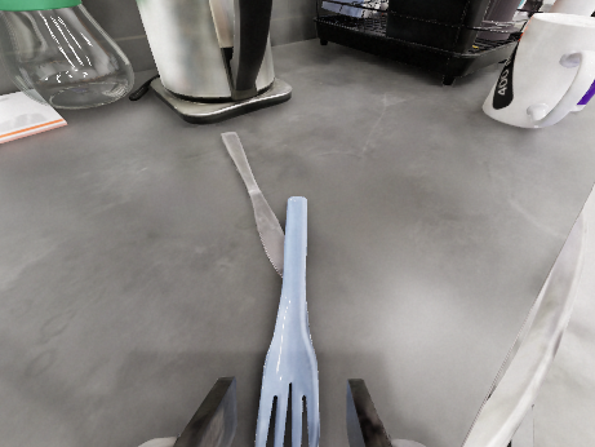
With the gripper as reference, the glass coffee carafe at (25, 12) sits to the left.
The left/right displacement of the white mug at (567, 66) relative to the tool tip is 29.2cm right.
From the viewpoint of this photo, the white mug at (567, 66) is 27.3cm away.
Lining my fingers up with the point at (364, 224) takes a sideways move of 5.2cm right.
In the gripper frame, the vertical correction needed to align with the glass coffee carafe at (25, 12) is 29.6cm up.
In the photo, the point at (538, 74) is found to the right of the gripper.
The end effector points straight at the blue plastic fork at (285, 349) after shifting 0.6cm left and 0.2cm up.
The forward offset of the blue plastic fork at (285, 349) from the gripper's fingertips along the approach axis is 3.7cm.
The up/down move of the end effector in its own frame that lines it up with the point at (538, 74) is 25.3cm up.
